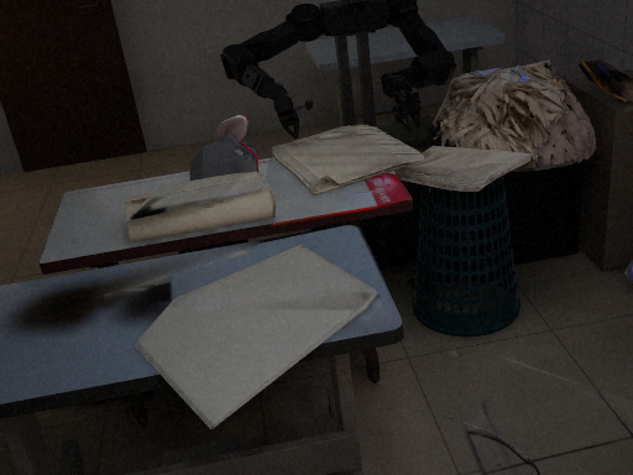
Estimate the distance between the camera and the flat cream fabric at 249,351.
1. 1.78 m 2. 2.82 m
1

How far away does the teal plastic laundry basket at 465,265 sit from the point where this was shot?
1. 5.75 m 2. 3.29 m
2

Okay, how far behind the spot at pixel 207,152 does the spot at pixel 469,98 sit?
1. 0.55 m 2. 0.91 m
1

Quick one: depth of the spot at pixel 585,130?
1. 1.54 m 2. 2.95 m 3. 0.80 m
2

Check which of the spot at pixel 590,104 and the spot at pixel 327,273 is farther from the camera.
1. the spot at pixel 590,104 2. the spot at pixel 327,273
1

Report the depth value at the spot at pixel 289,447.
1. 0.44 m 2. 2.12 m 3. 0.97 m
2

From the camera's point of view, is the spot at pixel 403,158 more than 2 m away?
1. No 2. Yes
2

What's the as-the-crow-flies distance from the flat cream fabric at 249,351 to the teal plastic laundry basket at 465,265?
1. 1.72 m 2. 7.81 m 3. 3.67 m
1

